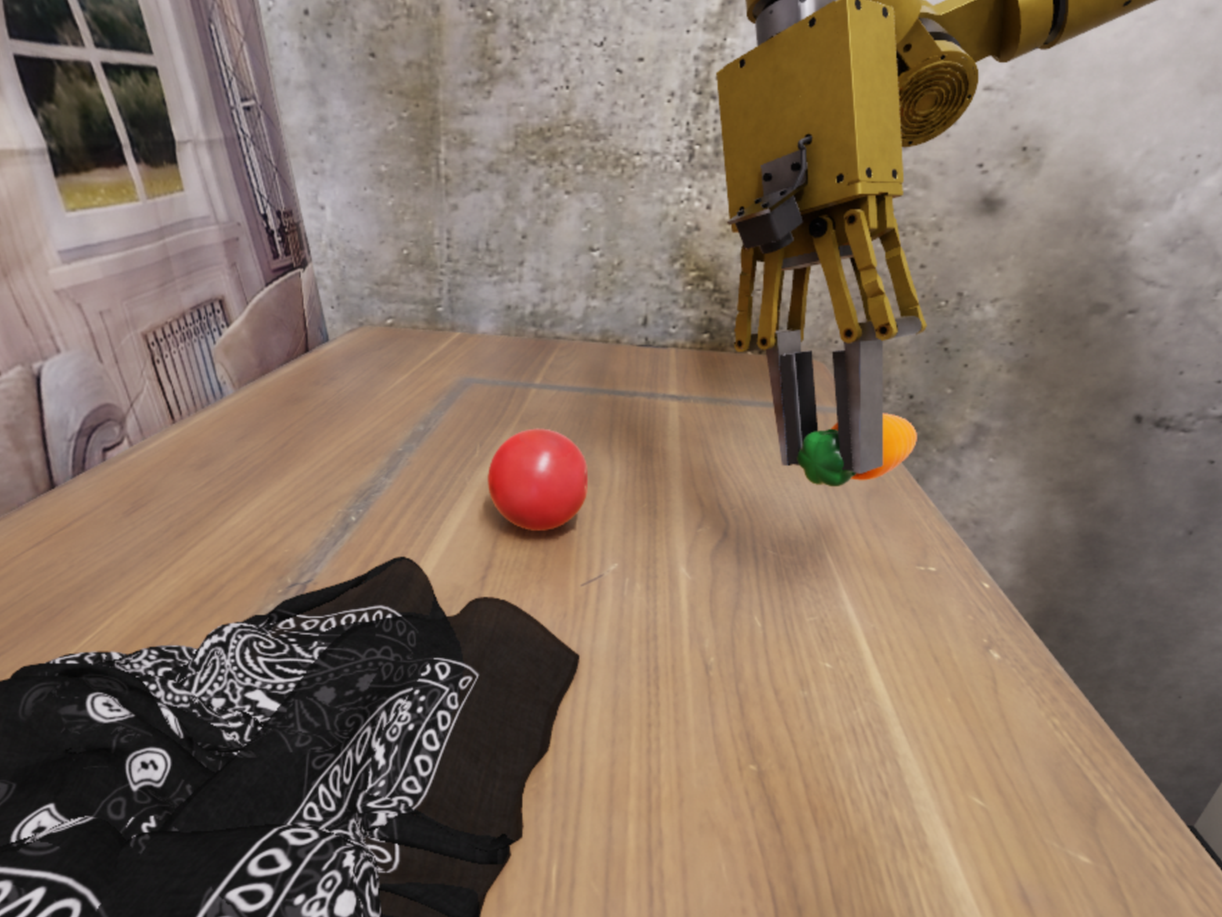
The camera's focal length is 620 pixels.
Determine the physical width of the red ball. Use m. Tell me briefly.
The red ball: about 0.074 m.
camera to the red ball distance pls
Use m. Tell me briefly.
Depth: 0.440 m.
